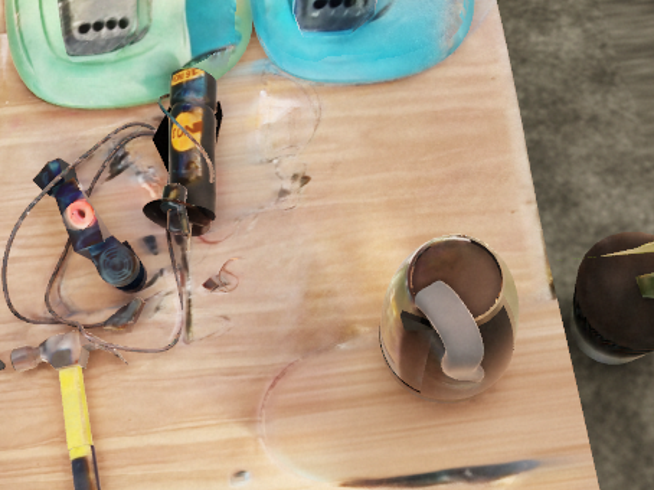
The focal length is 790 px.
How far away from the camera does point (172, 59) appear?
1066 millimetres

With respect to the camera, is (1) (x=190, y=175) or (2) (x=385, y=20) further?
(2) (x=385, y=20)

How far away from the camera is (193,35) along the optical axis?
106.8cm

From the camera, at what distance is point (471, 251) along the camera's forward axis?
74.4 centimetres

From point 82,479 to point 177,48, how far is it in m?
0.557

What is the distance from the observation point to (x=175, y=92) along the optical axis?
3.379 ft

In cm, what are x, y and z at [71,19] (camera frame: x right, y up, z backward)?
(-33.6, 29.7, -107.2)

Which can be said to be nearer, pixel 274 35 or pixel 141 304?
pixel 141 304

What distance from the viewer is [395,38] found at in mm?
1043

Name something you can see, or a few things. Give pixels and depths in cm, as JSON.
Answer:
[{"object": "potted plant", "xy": [634, 291], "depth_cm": 136.1}, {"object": "dark cord", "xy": [121, 323], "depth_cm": 95.6}, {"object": "rounded container", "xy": [440, 310], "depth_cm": 69.6}]

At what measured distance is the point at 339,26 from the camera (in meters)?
1.027

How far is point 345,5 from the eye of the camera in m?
1.040

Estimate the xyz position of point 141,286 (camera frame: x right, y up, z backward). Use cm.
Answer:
(-22.8, -5.1, -98.4)

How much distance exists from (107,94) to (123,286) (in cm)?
28.1

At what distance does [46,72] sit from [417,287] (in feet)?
2.059

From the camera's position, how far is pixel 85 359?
0.948 meters

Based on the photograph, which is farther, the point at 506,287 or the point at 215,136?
the point at 215,136

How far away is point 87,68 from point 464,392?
0.646 metres
